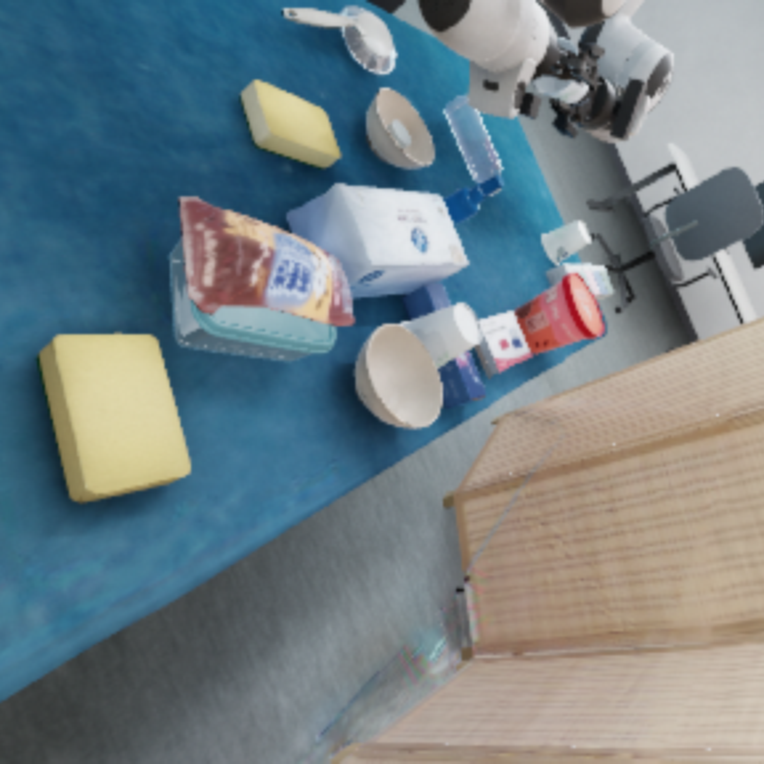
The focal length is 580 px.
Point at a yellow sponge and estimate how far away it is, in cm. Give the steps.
Position in the image: (104, 457)
Edge pixels: (93, 334), (132, 490)
Size in pixels = √((132 − 93)² + (490 − 334)²) = 161 px
True size ≈ 11.1 cm
Depth = focal length × true size / size in pixels = 580 × 11.1 / 161 = 40.0 cm
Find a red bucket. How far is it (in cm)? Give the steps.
Position in the image: (558, 322)
Edge pixels: (537, 297), (558, 347)
Size in pixels = √((558 − 537)² + (347 − 297)²) = 54 px
True size ≈ 9.2 cm
Depth = focal length × true size / size in pixels = 580 × 9.2 / 54 = 98.8 cm
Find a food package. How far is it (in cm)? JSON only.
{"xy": [234, 274], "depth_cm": 46.1}
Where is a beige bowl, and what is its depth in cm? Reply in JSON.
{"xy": [391, 378], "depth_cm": 67.9}
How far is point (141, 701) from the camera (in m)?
1.038
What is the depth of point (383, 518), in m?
1.667
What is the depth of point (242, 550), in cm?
46.8
